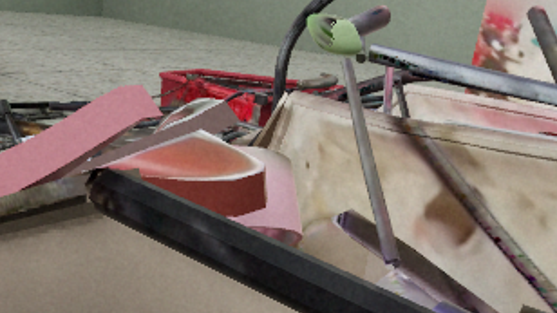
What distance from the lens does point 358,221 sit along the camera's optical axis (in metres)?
0.28

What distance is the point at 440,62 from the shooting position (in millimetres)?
344

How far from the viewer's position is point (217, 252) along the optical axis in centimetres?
10.4

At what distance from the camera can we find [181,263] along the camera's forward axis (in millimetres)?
115

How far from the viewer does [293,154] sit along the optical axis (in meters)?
0.38

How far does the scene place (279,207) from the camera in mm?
301

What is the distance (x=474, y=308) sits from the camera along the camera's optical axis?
0.794 feet

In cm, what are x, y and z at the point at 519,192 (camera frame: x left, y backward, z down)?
(-11.4, -28.7, 1.8)

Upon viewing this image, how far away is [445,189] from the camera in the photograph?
0.31 m

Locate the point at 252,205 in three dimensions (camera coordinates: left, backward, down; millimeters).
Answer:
(11, -228, 20)

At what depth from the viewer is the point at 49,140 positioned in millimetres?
250

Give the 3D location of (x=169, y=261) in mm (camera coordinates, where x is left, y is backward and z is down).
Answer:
(22, -116, 21)

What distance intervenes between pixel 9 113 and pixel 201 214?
790 millimetres
